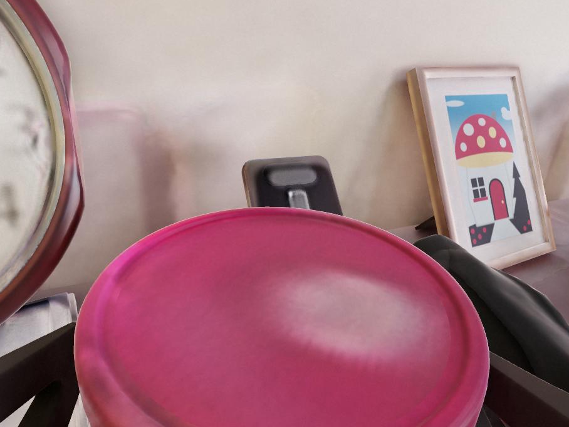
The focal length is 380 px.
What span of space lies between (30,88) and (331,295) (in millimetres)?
224

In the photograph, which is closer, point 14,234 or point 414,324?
point 414,324

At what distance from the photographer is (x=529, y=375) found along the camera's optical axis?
0.079 m

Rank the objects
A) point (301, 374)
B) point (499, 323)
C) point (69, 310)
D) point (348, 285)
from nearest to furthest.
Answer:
point (301, 374), point (348, 285), point (499, 323), point (69, 310)

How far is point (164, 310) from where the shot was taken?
75mm

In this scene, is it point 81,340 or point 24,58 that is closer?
point 81,340

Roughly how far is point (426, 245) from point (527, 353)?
0.110 m

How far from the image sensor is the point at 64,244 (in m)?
0.218

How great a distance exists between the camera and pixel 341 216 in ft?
0.372

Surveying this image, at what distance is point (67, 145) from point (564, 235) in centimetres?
51.7

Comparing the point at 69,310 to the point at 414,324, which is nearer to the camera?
the point at 414,324

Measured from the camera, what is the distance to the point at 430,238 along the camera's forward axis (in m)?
0.296

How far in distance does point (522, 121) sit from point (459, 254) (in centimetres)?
23.1

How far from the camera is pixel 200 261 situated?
90mm

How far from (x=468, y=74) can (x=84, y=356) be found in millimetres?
414

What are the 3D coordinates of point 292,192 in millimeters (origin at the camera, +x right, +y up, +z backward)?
(6, 15, -272)

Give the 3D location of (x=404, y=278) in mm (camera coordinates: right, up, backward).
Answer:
(28, -15, -89)

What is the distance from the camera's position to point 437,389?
62 mm

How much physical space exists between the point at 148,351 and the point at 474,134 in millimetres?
392

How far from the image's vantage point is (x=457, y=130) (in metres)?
0.371

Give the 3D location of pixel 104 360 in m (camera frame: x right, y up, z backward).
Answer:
(-0.030, -0.024, -0.062)

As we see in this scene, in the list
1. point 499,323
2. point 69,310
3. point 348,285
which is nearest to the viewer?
point 348,285

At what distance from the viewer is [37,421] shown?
8.8 cm
